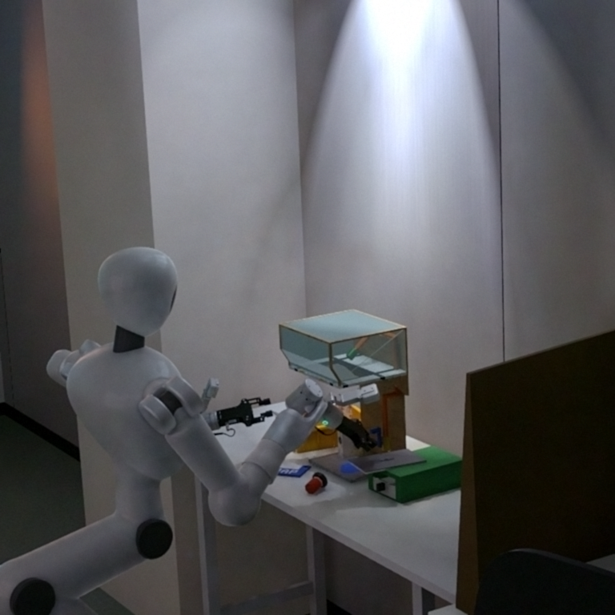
Query: The thin grey panel at <381, 461> — depth?
Result: The camera is 428 centimetres from the thin grey panel at <381, 461>.
Query: Is point <73, 550> nearer than 300 centimetres to the camera or not?
Result: No.
Query: how far away is point <366, 102> from the thin grey panel at <381, 461>
Result: roughly 106 centimetres
Query: Work out how far point <73, 550> is from point <580, 148>.
Result: Best guess: 157 centimetres.
Query: What's the distance from my viewpoint to point <580, 148>?
Result: I'd say 390 centimetres.
Query: Depth estimate for point <431, 403>, please.
Result: The camera is 462 centimetres from point <431, 403>.
Query: Depth-wise, point <132, 367> or point <366, 102>: which comes first?
Result: It's point <132, 367>.
